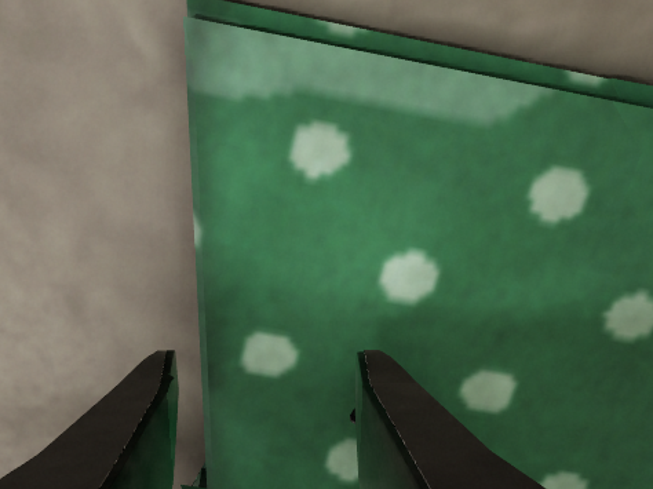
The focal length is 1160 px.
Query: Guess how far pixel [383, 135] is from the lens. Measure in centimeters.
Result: 16.5 cm
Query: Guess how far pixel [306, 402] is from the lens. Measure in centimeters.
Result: 18.7 cm
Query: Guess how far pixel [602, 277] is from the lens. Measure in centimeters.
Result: 17.8 cm
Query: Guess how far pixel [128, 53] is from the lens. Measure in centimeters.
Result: 16.6 cm
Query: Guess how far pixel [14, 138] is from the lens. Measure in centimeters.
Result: 17.3 cm
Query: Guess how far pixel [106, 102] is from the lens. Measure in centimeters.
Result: 17.0 cm
